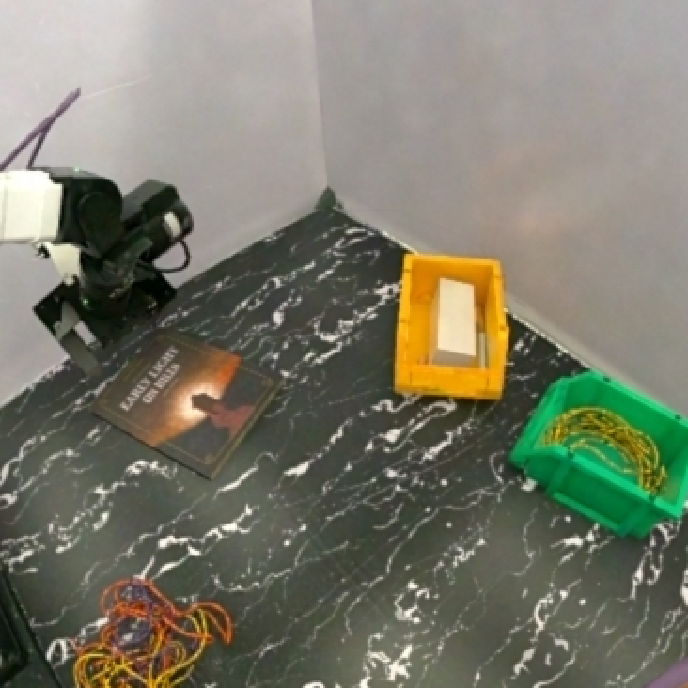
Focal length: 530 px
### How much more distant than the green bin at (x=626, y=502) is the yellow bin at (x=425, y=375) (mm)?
128

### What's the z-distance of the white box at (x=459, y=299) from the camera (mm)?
631

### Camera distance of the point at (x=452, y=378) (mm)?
563

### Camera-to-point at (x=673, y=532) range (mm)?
456

